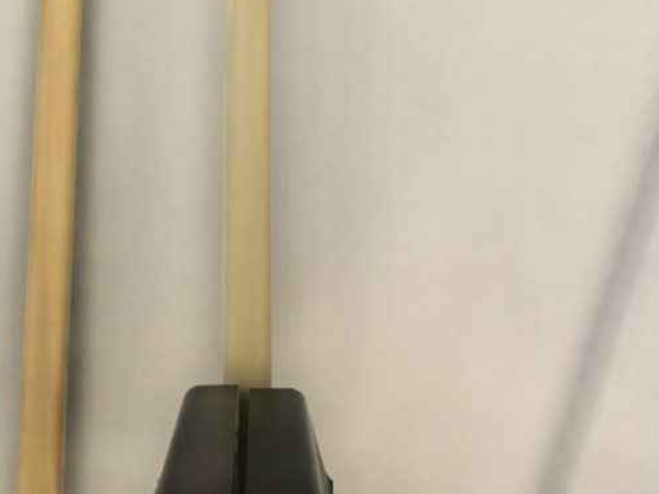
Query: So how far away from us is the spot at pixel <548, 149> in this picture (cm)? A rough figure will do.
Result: 13 centimeters
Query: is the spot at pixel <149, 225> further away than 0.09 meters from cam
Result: yes
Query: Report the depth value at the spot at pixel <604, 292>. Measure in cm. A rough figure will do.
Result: 13 centimeters
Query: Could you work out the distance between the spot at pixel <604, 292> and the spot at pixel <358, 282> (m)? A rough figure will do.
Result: 0.04 meters
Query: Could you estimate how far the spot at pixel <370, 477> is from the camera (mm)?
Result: 126 millimeters
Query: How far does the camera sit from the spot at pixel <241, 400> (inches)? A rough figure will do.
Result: 4 inches
